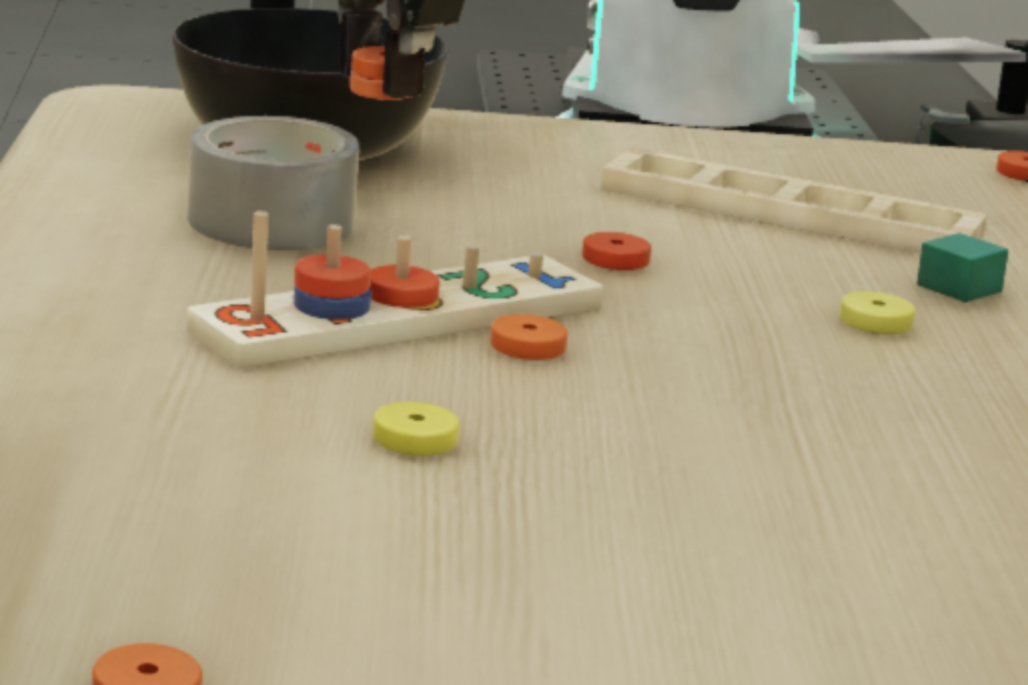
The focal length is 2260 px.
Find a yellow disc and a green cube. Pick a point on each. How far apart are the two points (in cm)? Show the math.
Yellow disc: at (882, 313), depth ≈ 113.6 cm
Green cube: at (970, 271), depth ≈ 118.5 cm
Gap in the image plane ≈ 6.2 cm
Depth gap = 118.5 − 113.6 = 4.9 cm
Distance = √(gap in the image plane² + depth gap²) = √(6.2² + 4.9²) = 7.9 cm
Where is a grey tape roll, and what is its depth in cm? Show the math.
Pixel: (319, 165)
Edge pixels: (188, 178), (356, 187)
Size in pixels = √((356 − 188)² + (187 − 178)²) = 168 px
True size ≈ 9.1 cm
Depth = focal length × true size / size in pixels = 2260 × 9.1 / 168 = 122.4 cm
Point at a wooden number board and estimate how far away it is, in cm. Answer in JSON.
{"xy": [485, 297], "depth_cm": 112.1}
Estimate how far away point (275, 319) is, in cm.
107.5
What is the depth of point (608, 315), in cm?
114.4
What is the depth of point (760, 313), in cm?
115.9
